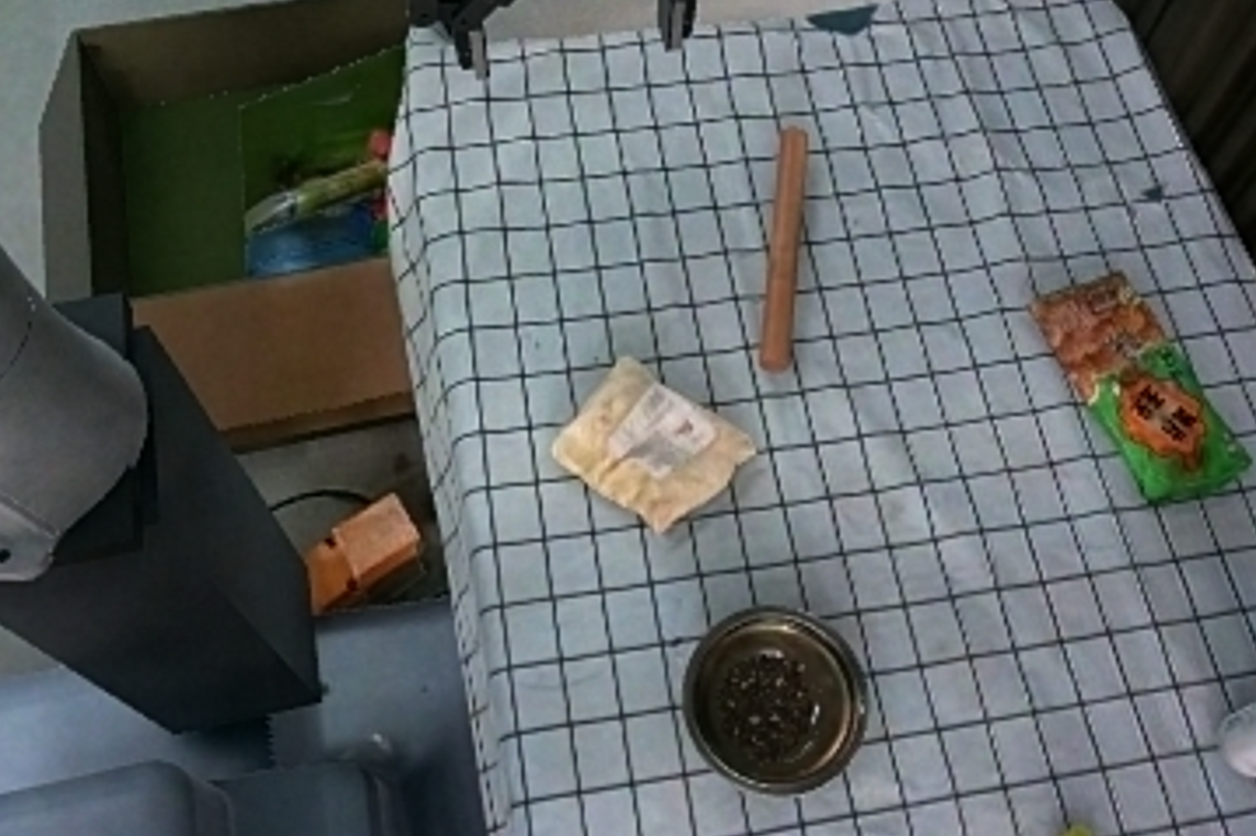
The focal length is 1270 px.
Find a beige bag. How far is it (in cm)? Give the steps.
Location: (683, 452)
Endpoints: (589, 399), (713, 495)
Span in pixels = √((713 − 589)² + (495 − 399)²) = 157 px
Actual span ≈ 12.6 cm
Depth = focal length × actual span / span in pixels = 1270 × 12.6 / 157 = 101.9 cm
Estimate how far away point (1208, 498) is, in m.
1.04
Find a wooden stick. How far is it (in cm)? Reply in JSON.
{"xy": [774, 362], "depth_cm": 105.2}
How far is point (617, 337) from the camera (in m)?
1.08
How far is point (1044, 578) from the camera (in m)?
1.00
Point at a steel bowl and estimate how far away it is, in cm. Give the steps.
Location: (830, 655)
Endpoints: (776, 605), (776, 797)
Span in pixels = 797 − 605 = 192 px
Actual span ≈ 13.3 cm
Depth = focal length × actual span / span in pixels = 1270 × 13.3 / 192 = 88.0 cm
